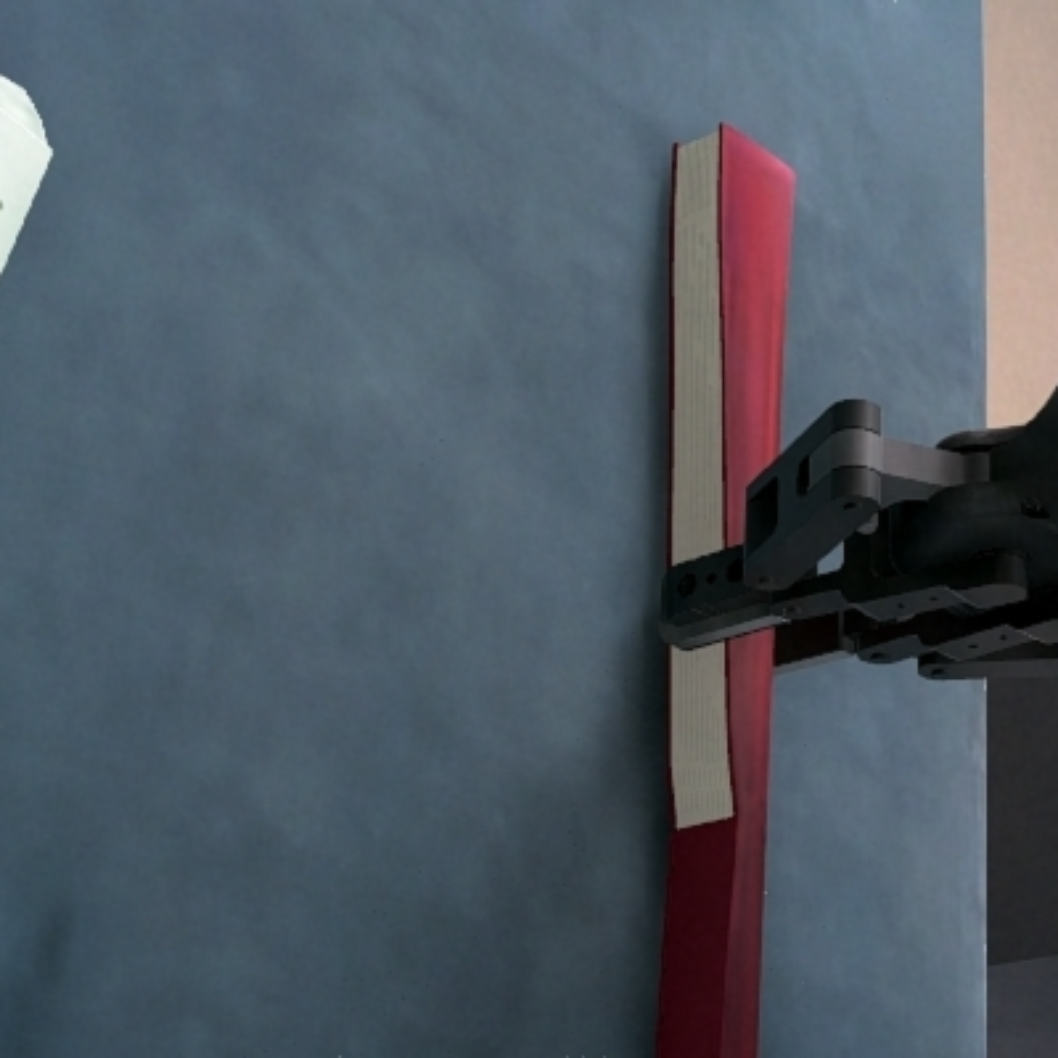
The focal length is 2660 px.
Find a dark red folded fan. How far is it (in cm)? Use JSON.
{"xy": [710, 408], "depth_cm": 70.4}
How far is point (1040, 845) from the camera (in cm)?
91.9
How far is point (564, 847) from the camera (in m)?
0.641
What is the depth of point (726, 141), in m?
0.733
